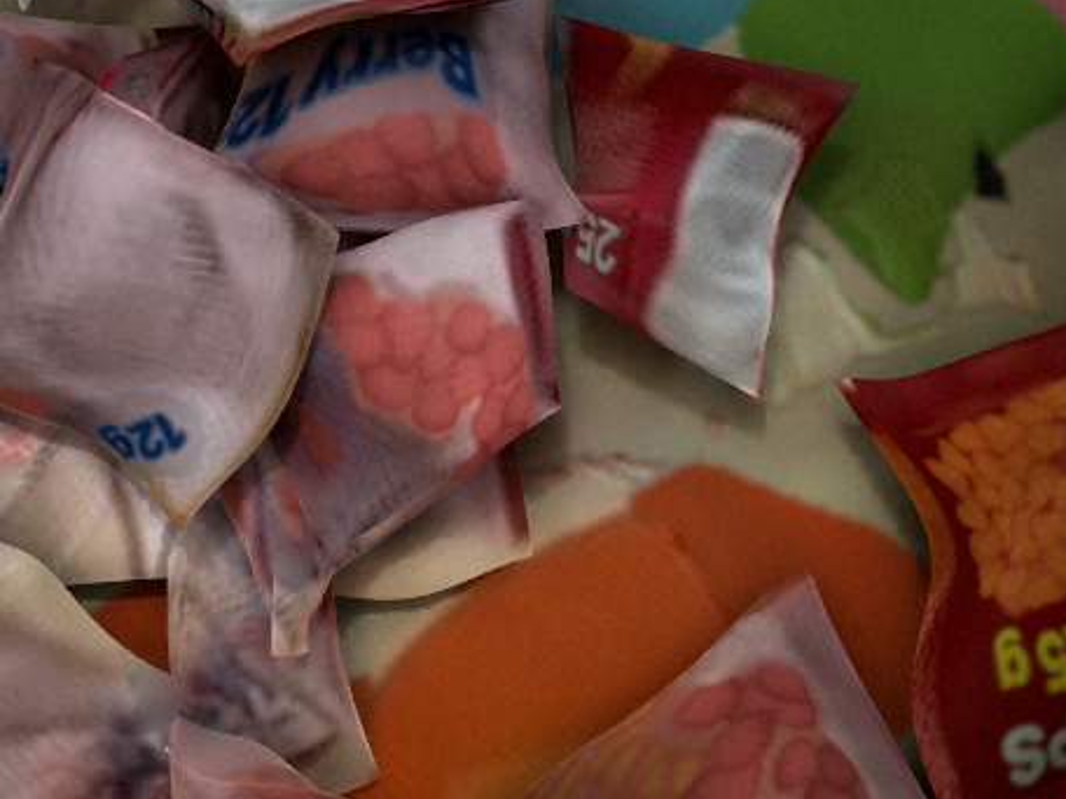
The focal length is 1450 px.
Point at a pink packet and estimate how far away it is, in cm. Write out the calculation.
Position in the image: (169, 253)
Edge pixels: (49, 424), (206, 149)
Apparent size = √((206 − 49)² + (424 − 149)²) = 317 px
True size ≈ 7.4 cm
Depth = focal length × true size / apparent size = 1450 × 7.4 / 317 = 33.8 cm
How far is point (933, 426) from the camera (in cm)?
33.8
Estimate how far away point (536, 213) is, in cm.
35.4
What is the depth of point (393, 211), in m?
0.361
